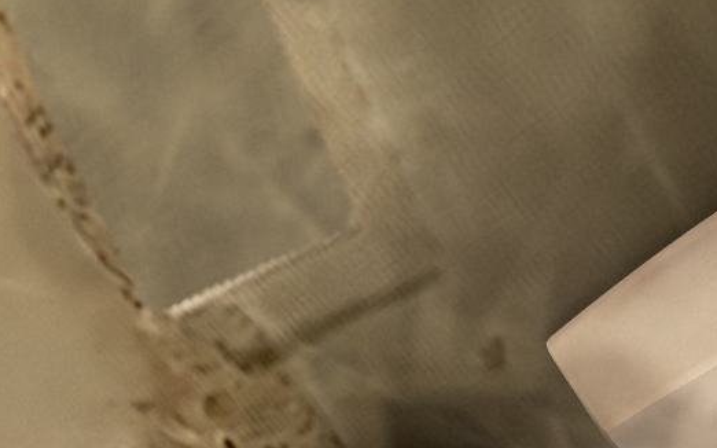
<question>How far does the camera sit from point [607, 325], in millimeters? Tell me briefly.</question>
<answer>Roughly 114 millimetres from the viewpoint.</answer>
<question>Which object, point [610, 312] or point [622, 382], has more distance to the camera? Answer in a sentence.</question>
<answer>My answer is point [610, 312].</answer>
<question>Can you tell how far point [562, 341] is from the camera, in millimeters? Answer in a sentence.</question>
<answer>The depth is 125 millimetres.</answer>
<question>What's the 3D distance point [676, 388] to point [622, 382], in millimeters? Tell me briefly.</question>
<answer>13 millimetres</answer>
